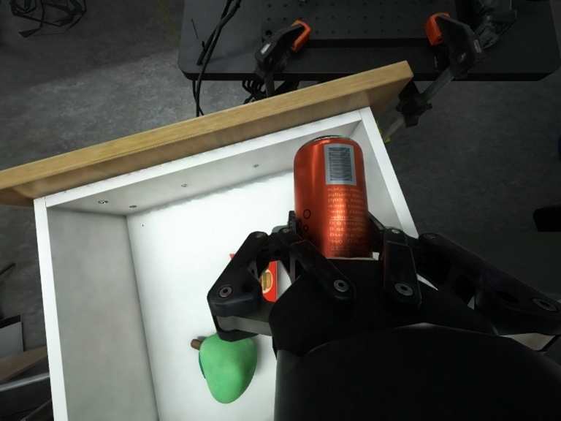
the spot at pixel <180, 196> further from lens than the green pear at <226, 386>
Answer: yes
Where along the depth axis is the spot at pixel <147, 394>, counting from the camera (millimetres)? Digits only.
Answer: 233
Estimate the real-world distance between the green pear at <226, 386> and the spot at pixel <166, 67>. Measure in millimetres. Digits only.
Answer: 1653
